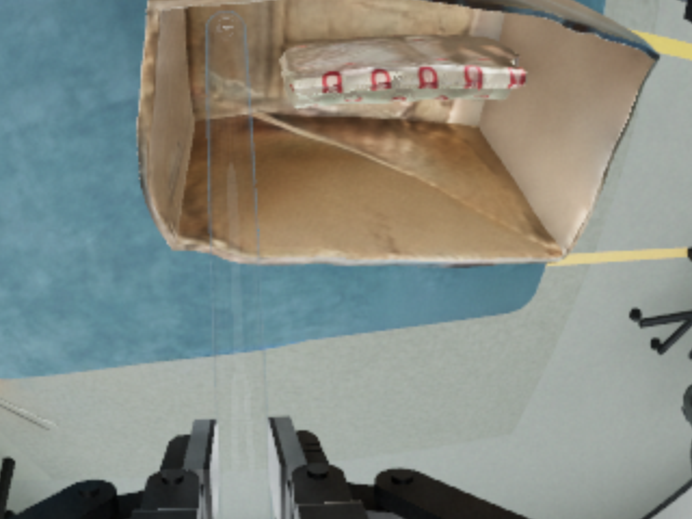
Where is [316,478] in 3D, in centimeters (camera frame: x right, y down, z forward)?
(-0.5, 4.8, 10.4)

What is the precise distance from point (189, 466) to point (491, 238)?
0.771ft

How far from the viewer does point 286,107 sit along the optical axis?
1.205 feet

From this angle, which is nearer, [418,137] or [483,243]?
[483,243]

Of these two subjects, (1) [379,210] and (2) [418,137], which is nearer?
(1) [379,210]

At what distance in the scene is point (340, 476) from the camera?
0.105 m

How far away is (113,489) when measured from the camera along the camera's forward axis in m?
0.092

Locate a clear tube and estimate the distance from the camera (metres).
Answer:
(236,325), 0.149 metres

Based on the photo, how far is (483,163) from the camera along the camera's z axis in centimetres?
35.9

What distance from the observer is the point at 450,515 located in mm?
89

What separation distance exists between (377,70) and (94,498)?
25.3cm

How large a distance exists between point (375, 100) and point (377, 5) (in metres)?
0.081

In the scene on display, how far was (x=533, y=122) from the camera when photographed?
0.324m

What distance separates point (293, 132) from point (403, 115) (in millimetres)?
93

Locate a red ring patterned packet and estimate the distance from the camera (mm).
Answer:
[437, 74], 274 mm

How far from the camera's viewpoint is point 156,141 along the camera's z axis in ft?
0.726

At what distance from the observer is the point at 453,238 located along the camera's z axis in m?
0.292

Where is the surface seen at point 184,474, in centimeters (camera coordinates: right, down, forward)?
(-3.5, 4.8, 10.2)

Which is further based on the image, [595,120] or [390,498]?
[595,120]
